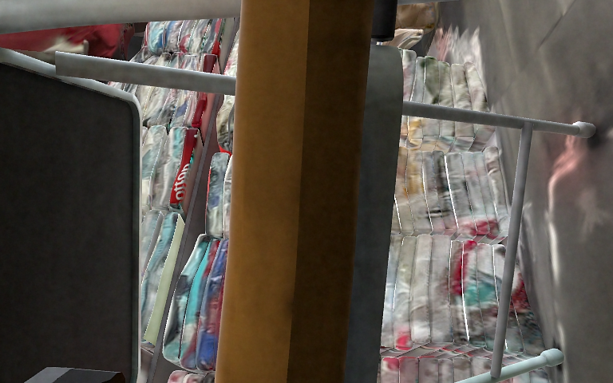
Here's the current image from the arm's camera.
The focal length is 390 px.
how much to nudge the hand left or right for pixel (x=7, y=361)
No need to be exact.

left by 9 inches

Which one is closer to the fingertips here, pixel (x=377, y=326) or pixel (x=118, y=191)?

pixel (x=377, y=326)

Quick check: fingertips to pixel (x=7, y=361), along the approach axis, how far? No need to be exact.

8 inches

